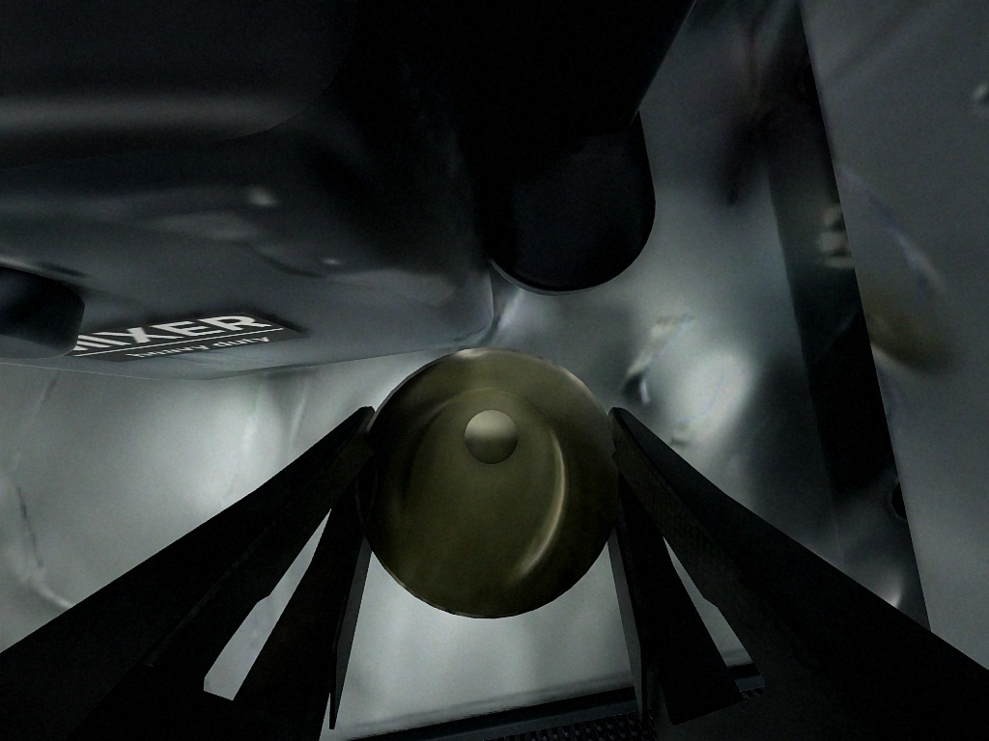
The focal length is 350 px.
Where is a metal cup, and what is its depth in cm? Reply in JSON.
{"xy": [508, 480], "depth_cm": 13.0}
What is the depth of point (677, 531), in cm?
5.6
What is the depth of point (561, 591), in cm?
8.1
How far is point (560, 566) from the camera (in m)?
0.087
